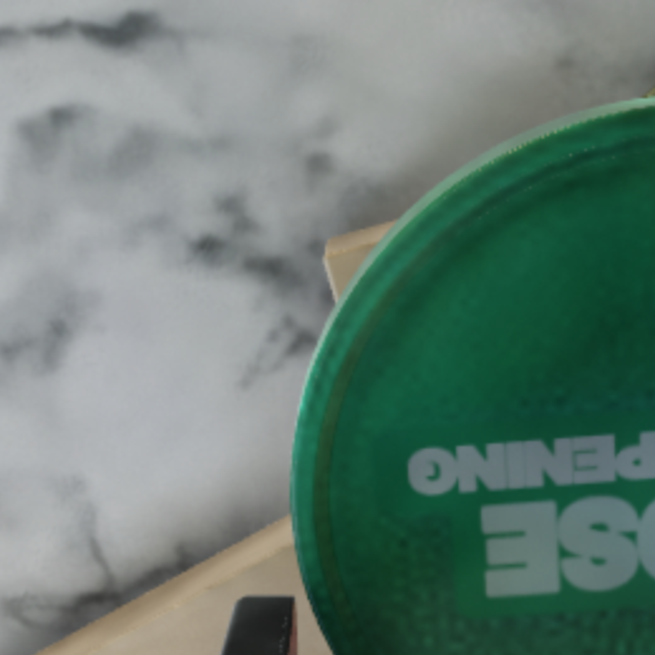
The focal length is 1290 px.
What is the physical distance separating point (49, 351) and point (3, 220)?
2.2 cm

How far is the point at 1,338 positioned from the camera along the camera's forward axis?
210 mm

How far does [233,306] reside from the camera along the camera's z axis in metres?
0.207

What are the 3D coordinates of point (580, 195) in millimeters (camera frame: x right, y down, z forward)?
(26, -13, 133)

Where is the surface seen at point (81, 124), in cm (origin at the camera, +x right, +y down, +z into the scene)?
(-3.7, -3.0, 20.1)

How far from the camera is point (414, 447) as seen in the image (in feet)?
0.464

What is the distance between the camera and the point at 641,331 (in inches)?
5.37

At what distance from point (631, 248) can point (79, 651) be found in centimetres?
12.1

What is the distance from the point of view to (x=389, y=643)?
0.484 ft

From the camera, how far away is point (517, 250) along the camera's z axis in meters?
0.135

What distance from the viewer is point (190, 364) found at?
210mm

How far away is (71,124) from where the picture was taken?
201 mm

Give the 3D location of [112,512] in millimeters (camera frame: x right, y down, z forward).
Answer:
(-36, 31, 216)

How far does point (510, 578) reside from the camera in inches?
5.69
